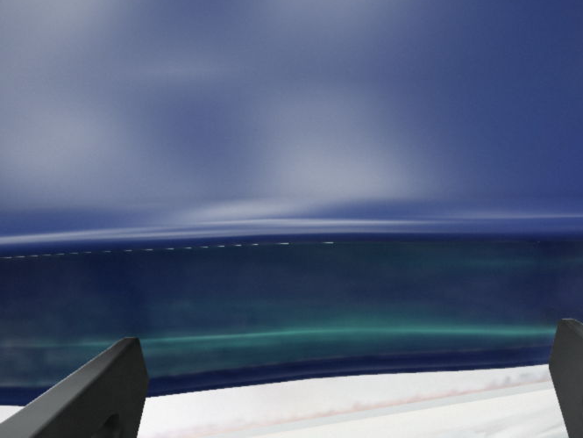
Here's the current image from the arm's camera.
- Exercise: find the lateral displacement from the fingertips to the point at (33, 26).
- 2 inches to the left
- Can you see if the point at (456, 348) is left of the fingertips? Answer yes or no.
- no
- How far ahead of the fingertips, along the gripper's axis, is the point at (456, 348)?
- roughly 1 inch
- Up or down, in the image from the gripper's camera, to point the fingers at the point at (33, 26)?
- up
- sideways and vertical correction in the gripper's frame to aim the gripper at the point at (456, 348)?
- 1 inch to the right, 1 inch down
